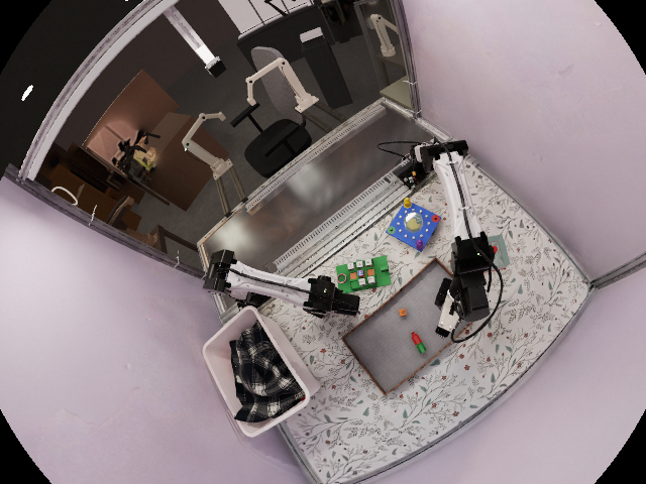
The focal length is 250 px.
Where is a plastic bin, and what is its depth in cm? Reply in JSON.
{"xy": [221, 371], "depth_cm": 71.6}
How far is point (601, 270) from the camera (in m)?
0.453
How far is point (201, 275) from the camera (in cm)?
101.3
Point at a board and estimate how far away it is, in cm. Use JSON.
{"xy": [412, 223], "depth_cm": 75.5}
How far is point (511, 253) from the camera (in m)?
0.653
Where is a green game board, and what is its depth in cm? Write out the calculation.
Location: (384, 277)
Edges: (337, 280), (388, 269)
Span in pixels = √((388 − 337)² + (280 − 269)²) = 52 px
Actual span ≈ 17.5 cm
Distance = focal length × actual span / span in pixels = 250 × 17.5 / 52 = 84.1 cm
